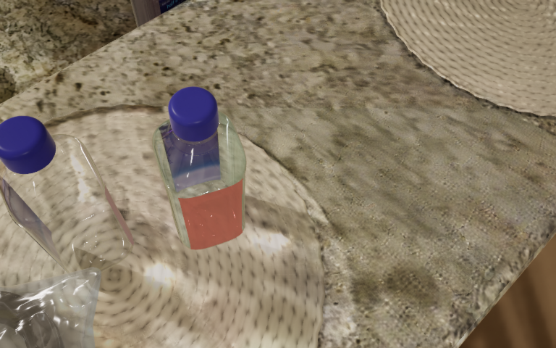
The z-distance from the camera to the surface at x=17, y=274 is 42.8 centimeters.
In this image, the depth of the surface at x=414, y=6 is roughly 61.9 centimeters.
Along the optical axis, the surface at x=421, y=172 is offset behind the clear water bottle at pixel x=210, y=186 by 16.8 centimeters.
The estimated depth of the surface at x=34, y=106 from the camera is 51.6 centimeters.
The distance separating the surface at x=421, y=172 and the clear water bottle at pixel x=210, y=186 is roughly 25.7 centimeters.
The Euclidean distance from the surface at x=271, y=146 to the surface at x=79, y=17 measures 41.8 centimeters.
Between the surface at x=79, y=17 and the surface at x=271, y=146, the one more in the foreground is the surface at x=271, y=146.
